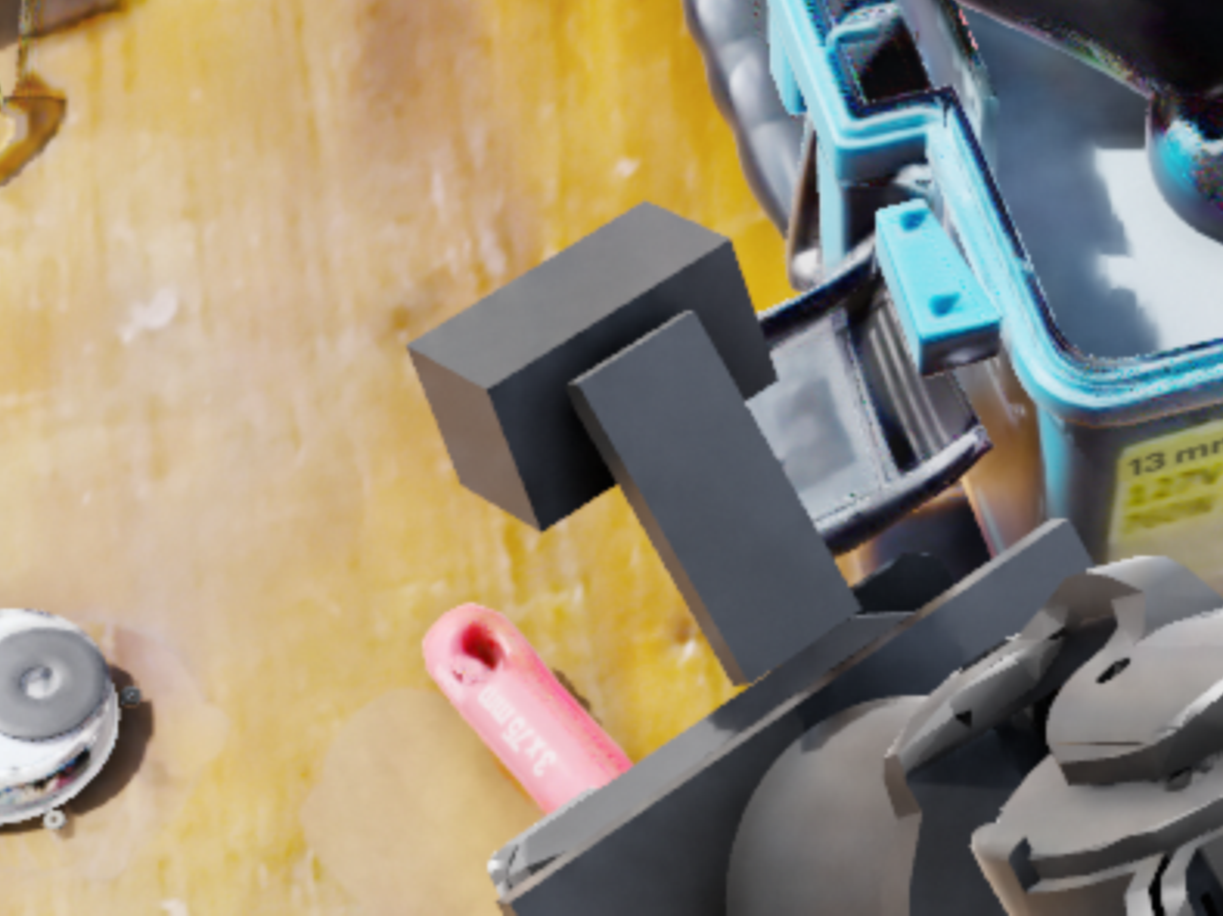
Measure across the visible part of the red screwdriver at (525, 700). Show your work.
Physical size ≈ 1.6 cm
Endpoints: (481, 738), (553, 677)
Size in the image = sqrt((553 - 481)^2 + (738 - 677)^2) = 94 px
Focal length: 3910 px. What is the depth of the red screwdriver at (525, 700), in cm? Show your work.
Distance = focal length * physical size / size in the image = 3910 * 1.6 / 94 = 66.6 cm
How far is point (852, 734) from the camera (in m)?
0.539
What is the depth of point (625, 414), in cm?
53.1
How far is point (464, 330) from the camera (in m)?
0.541
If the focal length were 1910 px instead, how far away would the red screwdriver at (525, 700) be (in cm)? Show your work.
Distance = focal length * physical size / size in the image = 1910 * 1.6 / 94 = 32.5 cm
